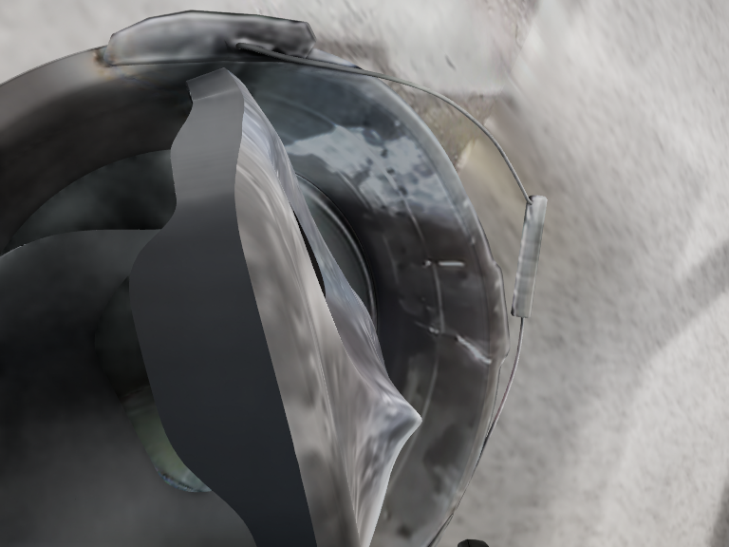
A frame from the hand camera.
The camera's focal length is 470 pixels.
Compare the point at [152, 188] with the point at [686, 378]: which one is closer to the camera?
The point at [152, 188].
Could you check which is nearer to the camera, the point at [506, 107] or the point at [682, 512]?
The point at [506, 107].
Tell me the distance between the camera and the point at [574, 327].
~698 mm.
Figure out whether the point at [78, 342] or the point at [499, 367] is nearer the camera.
The point at [78, 342].
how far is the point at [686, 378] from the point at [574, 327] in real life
~398 mm.
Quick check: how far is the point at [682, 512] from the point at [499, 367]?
~932 mm.
